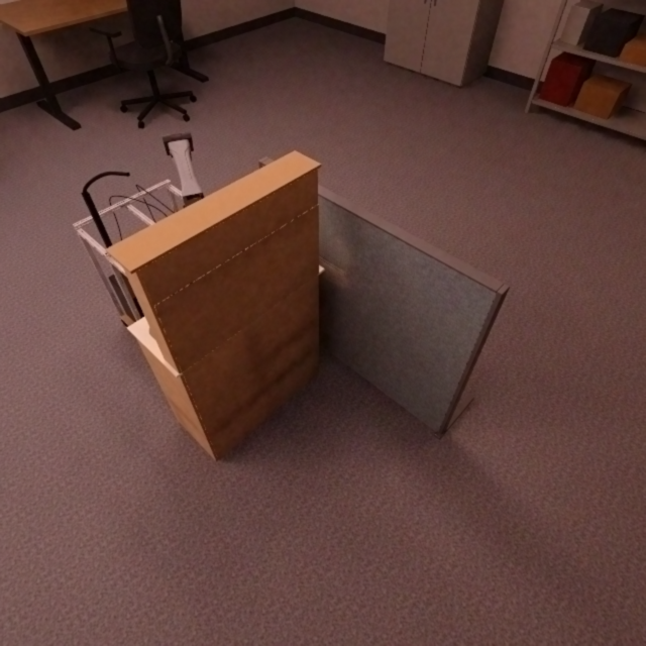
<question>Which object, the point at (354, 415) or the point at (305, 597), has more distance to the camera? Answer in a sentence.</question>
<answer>The farther one is the point at (354, 415).</answer>
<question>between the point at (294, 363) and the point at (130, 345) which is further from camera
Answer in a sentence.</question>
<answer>The point at (130, 345), it's more distant.</answer>
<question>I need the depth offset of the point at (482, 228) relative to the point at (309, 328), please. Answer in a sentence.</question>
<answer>It's 1.02 m deeper.</answer>
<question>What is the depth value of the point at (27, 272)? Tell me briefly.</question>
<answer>Estimated at 2.60 m.</answer>
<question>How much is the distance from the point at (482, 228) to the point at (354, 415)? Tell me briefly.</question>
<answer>About 1.59 m, straight-line.</answer>
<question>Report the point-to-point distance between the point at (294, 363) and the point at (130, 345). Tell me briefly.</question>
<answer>About 0.91 m, straight-line.</answer>
